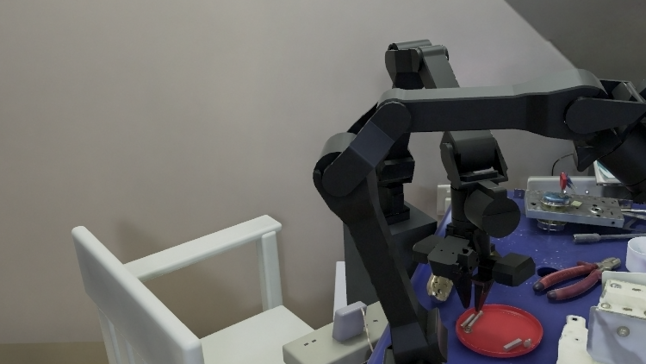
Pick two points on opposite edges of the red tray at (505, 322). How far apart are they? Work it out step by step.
Actual span ~ 13.2 cm
Edge pixels: (455, 330), (542, 330)
Apparent span = 542 - 455 = 87 px
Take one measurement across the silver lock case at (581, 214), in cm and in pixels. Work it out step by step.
Actual span ~ 18.1 cm
Edge pixels: (525, 209), (624, 219)
Apparent span = sqrt((624 - 525)**2 + (219 - 209)**2) = 100 px
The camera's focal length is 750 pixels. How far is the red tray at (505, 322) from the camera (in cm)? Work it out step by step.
Depth = focal length * actual span / apparent span = 750 * 13.2 / 87 = 113.8 cm
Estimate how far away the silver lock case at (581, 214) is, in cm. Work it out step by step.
Depth = focal length * actual span / apparent span = 750 * 18.1 / 100 = 135.8 cm
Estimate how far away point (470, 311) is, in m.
1.200
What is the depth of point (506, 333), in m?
1.154
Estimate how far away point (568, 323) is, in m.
1.167
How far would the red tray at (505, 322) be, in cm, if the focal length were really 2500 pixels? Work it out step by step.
Depth = focal length * actual span / apparent span = 2500 * 13.2 / 87 = 379.3 cm
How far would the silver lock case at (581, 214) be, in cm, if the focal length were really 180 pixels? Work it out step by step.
Depth = focal length * actual span / apparent span = 180 * 18.1 / 100 = 32.6 cm
